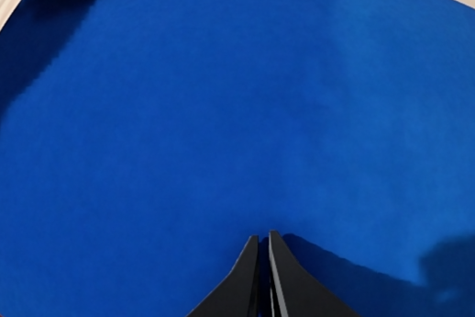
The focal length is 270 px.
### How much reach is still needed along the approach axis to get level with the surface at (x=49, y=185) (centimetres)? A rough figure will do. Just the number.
2

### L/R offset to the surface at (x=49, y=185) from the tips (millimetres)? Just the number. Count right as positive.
-121

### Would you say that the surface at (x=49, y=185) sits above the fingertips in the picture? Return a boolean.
true

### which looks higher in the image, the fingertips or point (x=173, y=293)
the fingertips

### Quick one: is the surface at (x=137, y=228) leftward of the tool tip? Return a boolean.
true

